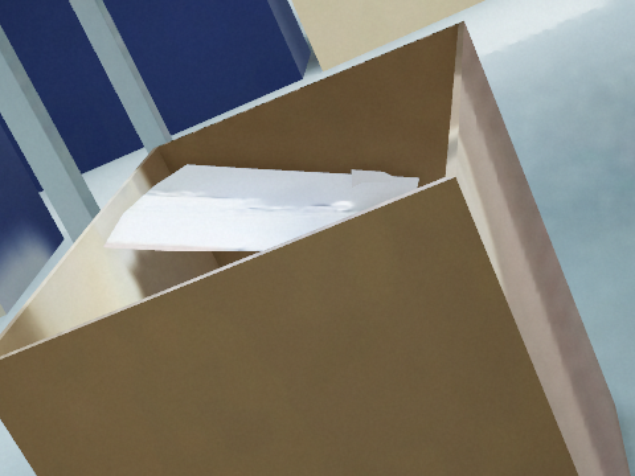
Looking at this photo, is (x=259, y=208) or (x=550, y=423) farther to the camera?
(x=259, y=208)

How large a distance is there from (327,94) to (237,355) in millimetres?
386

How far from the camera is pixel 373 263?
0.533 meters

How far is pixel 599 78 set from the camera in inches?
75.22

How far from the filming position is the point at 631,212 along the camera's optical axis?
1.343 metres

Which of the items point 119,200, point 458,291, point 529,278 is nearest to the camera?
point 458,291

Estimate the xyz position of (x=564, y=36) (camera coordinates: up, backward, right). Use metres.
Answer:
(0.445, -2.298, 0.544)

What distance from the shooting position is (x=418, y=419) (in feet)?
1.852

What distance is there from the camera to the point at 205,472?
0.582 m

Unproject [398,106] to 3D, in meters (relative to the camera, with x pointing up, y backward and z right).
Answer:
(0.112, -0.887, 0.069)

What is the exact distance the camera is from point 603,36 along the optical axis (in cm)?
215.9

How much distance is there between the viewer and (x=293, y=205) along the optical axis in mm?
835

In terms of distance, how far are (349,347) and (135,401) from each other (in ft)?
0.399

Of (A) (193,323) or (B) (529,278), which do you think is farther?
(B) (529,278)

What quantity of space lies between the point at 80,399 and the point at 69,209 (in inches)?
31.03

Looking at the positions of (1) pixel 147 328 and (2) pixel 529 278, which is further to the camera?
(2) pixel 529 278

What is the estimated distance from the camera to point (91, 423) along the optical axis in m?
0.574

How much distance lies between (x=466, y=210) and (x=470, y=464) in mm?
148

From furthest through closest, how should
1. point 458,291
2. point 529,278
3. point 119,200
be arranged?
point 119,200 → point 529,278 → point 458,291

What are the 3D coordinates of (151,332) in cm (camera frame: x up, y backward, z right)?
(-5.0, -55.2, -8.8)

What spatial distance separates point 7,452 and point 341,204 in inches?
34.75

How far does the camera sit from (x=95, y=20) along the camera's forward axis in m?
1.692

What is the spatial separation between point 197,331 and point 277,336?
0.138 feet
